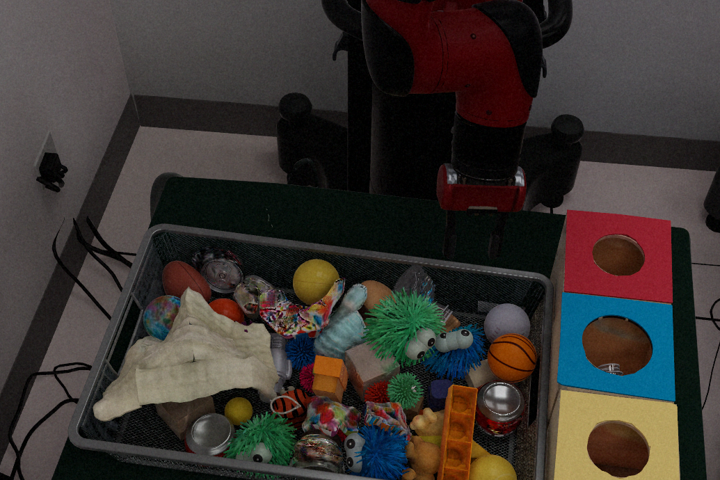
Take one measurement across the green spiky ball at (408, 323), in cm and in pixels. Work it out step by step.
True span ≈ 9.3 cm
Edge pixels: (376, 355), (431, 302)
Span in pixels = √((431 − 376)² + (355 − 302)²) = 76 px
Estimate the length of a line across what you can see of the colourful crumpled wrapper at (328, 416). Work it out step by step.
True span ≈ 6.2 cm
Edge pixels: (306, 413), (360, 421)
Span in pixels = √((360 − 306)² + (421 − 413)²) = 55 px
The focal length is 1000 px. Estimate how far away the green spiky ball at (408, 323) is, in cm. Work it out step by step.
Distance = focal length × true span ÷ span in pixels = 1000 × 9.3 ÷ 76 = 122.4 cm
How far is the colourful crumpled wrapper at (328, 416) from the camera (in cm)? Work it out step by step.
Distance = focal length × true span ÷ span in pixels = 1000 × 6.2 ÷ 55 = 112.7 cm
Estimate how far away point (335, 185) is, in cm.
219.8
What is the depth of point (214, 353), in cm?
112.0
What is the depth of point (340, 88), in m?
2.417
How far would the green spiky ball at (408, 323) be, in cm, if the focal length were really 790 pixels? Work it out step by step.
Distance = focal length × true span ÷ span in pixels = 790 × 9.3 ÷ 76 = 96.7 cm
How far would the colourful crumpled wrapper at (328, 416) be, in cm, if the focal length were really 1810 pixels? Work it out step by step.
Distance = focal length × true span ÷ span in pixels = 1810 × 6.2 ÷ 55 = 204.0 cm
